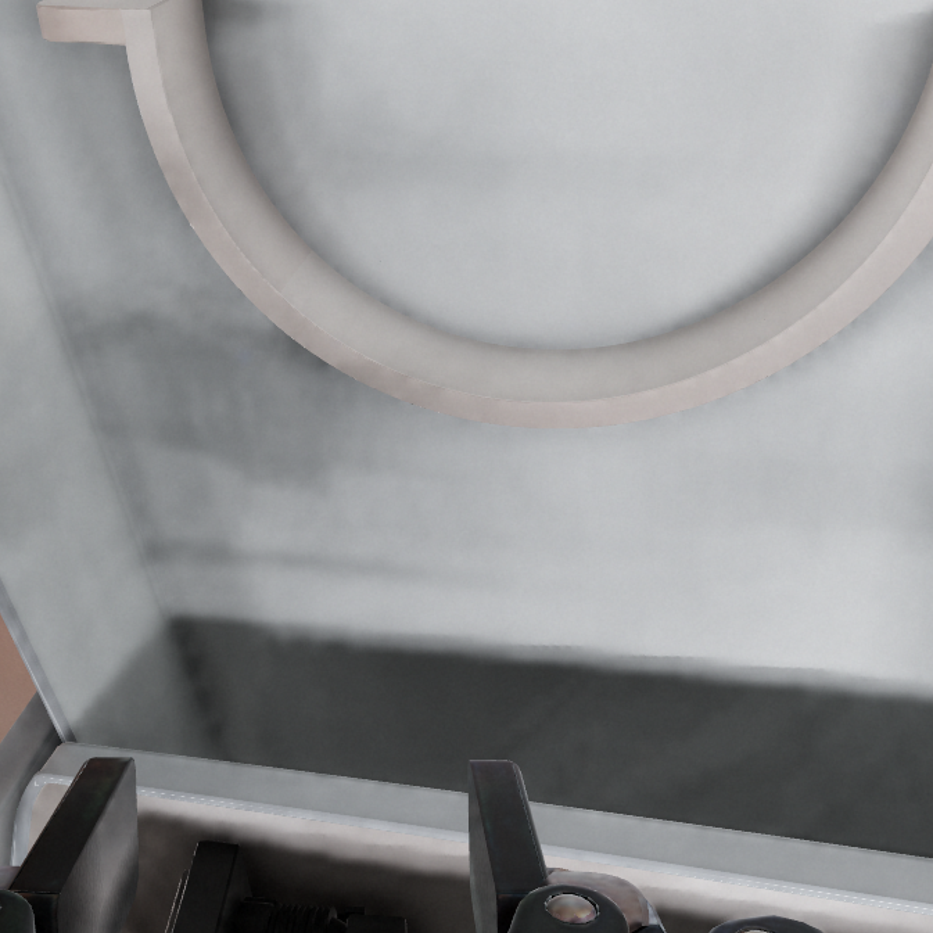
| gap fingertips the white half pipe clamp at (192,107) | 0.146 m |
| L/R of the surface at (868,442) w.r.t. gripper | Right |
| forward distance from the jaw tips along the tool axis to the surface at (868,442) | 0.086 m |
